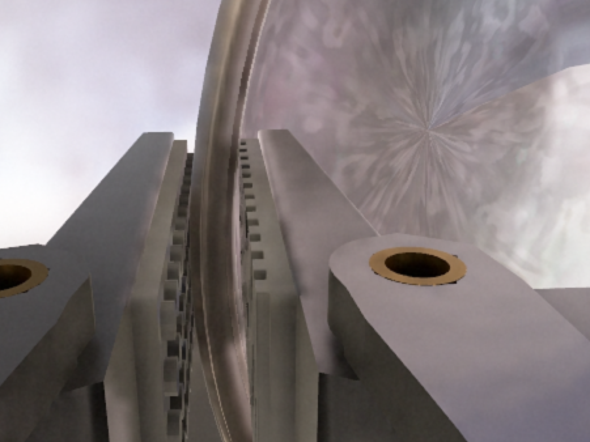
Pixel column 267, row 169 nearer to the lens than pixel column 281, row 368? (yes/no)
No.
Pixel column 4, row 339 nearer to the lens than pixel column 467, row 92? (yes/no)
Yes.
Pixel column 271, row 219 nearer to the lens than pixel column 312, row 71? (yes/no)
Yes.
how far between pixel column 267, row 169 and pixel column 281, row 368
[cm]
3.4 cm.
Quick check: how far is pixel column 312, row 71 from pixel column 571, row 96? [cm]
8.6 cm.
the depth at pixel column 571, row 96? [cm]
19.0 cm.
